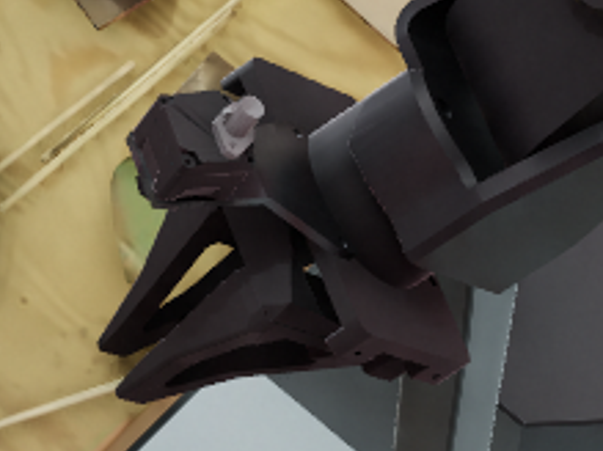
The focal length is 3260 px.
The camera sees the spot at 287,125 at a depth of 995 millimeters.
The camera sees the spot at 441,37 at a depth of 1000 millimeters.
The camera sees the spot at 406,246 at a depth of 968 millimeters.
